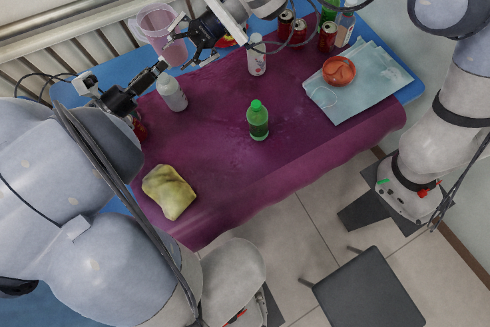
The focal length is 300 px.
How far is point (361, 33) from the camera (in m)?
1.195
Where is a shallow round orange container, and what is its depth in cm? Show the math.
Pixel: (332, 70)
Edges: (322, 71), (356, 71)
Size in the image = 356 − 322 = 34 px
Actual size ≈ 12.1 cm
Distance = focal length × actual size / size in the image = 300 × 12.1 / 34 = 106.8 cm
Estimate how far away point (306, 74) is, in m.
1.108
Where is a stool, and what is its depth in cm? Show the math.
Pixel: (368, 286)
Edges: (330, 326), (399, 280)
Size in the image = √((399 − 330)² + (326 − 280)²) = 83 px
Actual size ≈ 29.7 cm
Distance = focal length × actual size / size in the image = 300 × 29.7 / 83 = 107.3 cm
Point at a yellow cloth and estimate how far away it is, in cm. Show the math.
Pixel: (174, 202)
Edges: (149, 171), (184, 209)
Size in the image = √((184 − 149)² + (209 − 171)²) = 52 px
Actual size ≈ 16.5 cm
Distance = focal length × actual size / size in the image = 300 × 16.5 / 52 = 95.2 cm
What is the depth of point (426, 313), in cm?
142.9
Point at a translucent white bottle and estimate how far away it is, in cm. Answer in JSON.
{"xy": [175, 98], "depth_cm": 95.6}
